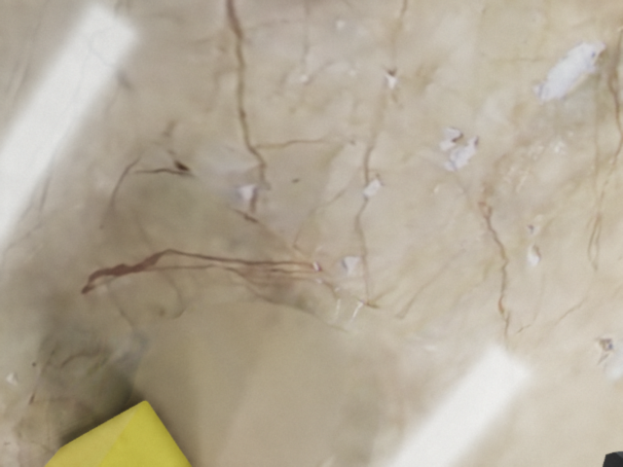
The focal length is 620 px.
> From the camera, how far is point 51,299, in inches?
Maybe 11.6 inches.
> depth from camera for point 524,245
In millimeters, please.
Estimated at 281 millimeters.
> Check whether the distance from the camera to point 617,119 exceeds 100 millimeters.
yes
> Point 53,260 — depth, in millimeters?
Maybe 291 millimeters.
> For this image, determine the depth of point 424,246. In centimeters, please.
Depth: 28.3 centimeters.
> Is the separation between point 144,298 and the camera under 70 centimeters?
yes
